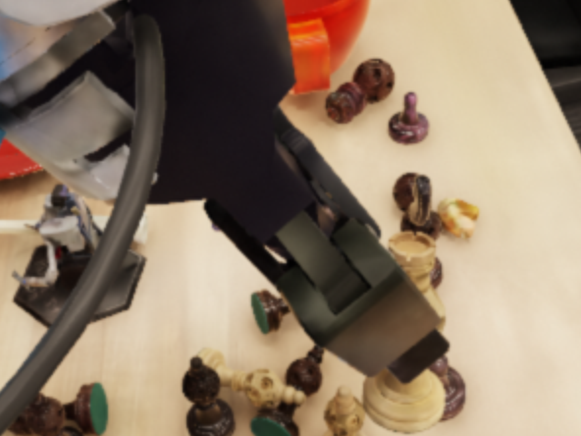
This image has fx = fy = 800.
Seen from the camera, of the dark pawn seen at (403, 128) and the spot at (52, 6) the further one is the dark pawn seen at (403, 128).
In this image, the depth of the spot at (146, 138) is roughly 14.3 centimetres.
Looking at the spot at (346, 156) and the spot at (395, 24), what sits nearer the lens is the spot at (346, 156).
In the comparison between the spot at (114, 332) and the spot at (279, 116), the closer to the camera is the spot at (279, 116).
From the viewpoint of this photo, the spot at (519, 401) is 46.9 centimetres away.
